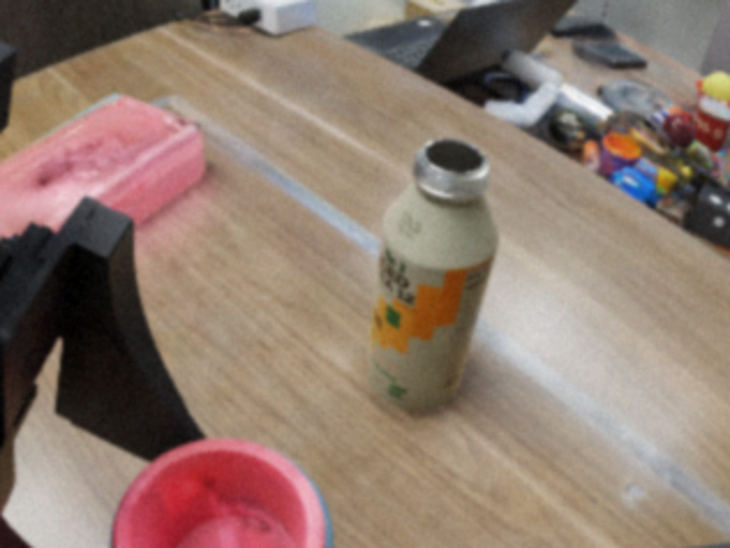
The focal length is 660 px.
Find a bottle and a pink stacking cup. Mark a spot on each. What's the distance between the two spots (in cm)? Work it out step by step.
Bottle: at (444, 193), depth ≈ 31.8 cm
Pink stacking cup: at (225, 512), depth ≈ 25.3 cm
Difference across the image ≈ 17.1 cm
Depth difference = 31.8 - 25.3 = 6.5 cm
Total distance = √(difference across the image² + depth difference²) = √(17.1² + 6.5²) = 18.3 cm
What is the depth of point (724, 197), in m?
0.779
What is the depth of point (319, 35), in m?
0.817
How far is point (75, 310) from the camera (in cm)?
19.3
